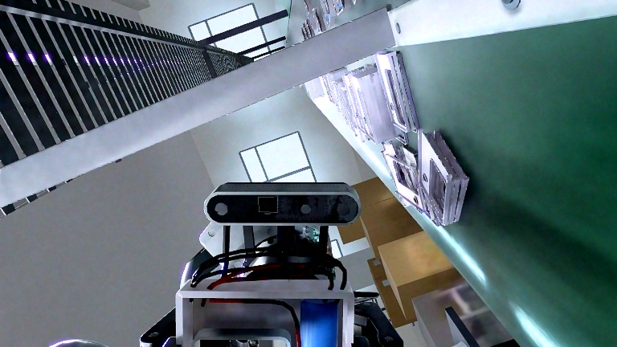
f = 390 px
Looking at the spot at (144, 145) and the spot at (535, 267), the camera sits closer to the spot at (535, 267).
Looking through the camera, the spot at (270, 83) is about 18.0 inches away.
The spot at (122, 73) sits 42.6 inches from the camera.
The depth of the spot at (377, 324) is 9.6 inches.
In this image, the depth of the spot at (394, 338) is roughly 8.9 inches.
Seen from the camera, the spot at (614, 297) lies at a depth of 8.7 inches.
